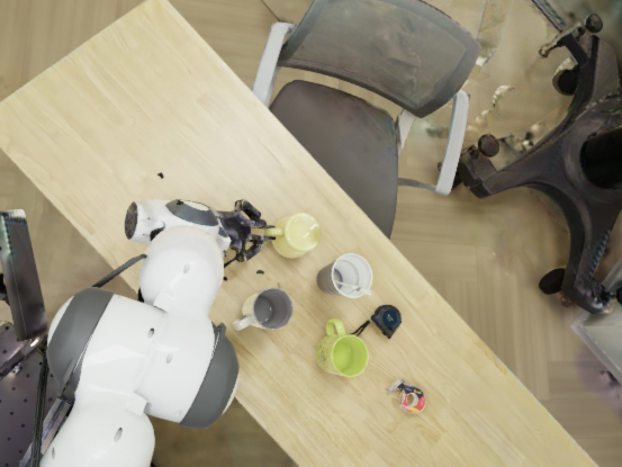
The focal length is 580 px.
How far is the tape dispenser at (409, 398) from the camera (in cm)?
124.3
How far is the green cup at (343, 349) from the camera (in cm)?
128.3
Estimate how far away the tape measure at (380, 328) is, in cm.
138.8
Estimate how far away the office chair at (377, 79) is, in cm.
151.8
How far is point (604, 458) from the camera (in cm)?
218.8
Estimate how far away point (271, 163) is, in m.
1.36
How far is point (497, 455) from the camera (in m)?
1.35
